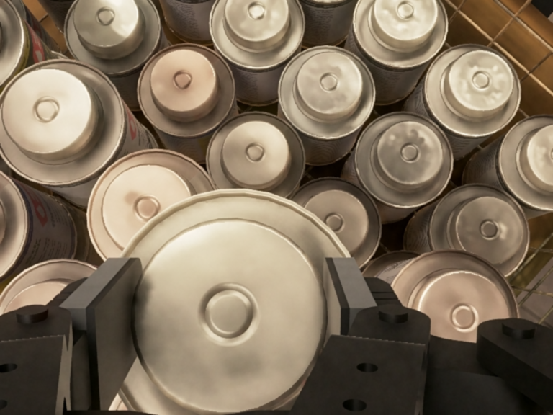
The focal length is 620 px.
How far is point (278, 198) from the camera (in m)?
0.157
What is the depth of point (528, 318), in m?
1.236
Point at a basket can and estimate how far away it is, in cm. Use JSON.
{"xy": [325, 92], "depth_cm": 39.5}
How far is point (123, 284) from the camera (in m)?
0.128
